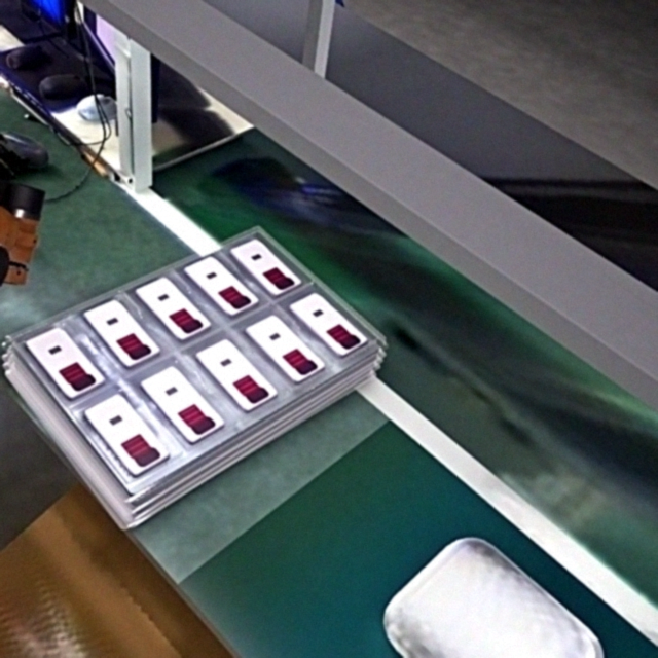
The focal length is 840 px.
The camera's distance to the black mouse located at x=48, y=86 comes out to 183 centimeters.
The front-to-back separation from the spot at x=272, y=609 back to the spot at x=79, y=507 is 20 centimeters.
From the lens, the spot at x=70, y=297 is about 151 centimeters away.
Taking depth into account, the black mouse located at x=48, y=86 and the spot at x=70, y=297 are 59 centimeters apart.
As the crow flies, the spot at x=332, y=403 to the spot at x=58, y=65 is 111 centimeters.
